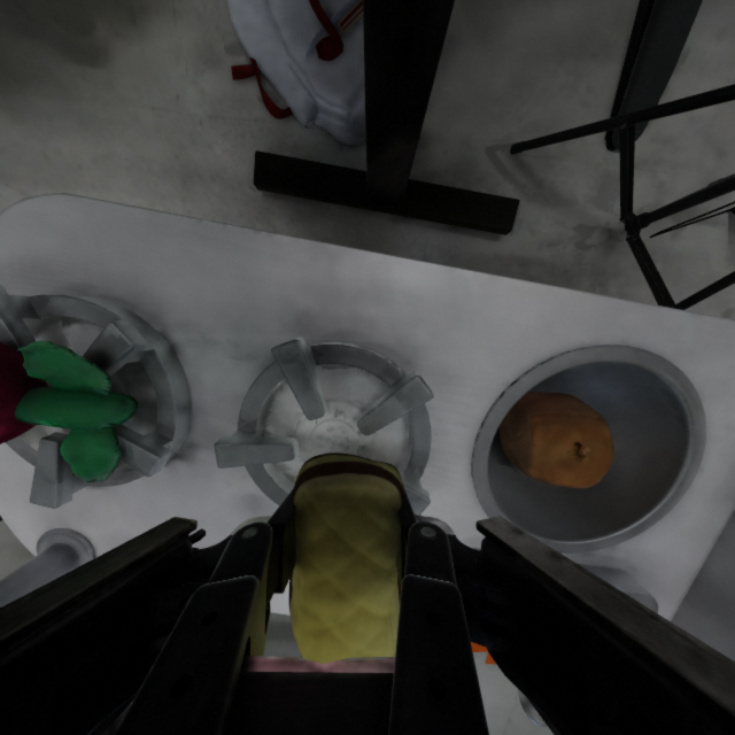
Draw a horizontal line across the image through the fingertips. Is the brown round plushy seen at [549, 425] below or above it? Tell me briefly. In the image, the brown round plushy seen at [549, 425] is above the fingertips.
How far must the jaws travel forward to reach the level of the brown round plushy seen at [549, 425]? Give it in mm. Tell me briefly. About 52 mm.
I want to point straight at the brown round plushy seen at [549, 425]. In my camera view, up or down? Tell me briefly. I'd say up.
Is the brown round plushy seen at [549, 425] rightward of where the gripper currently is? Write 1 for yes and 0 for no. 1
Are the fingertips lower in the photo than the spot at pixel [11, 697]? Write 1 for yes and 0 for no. 0.
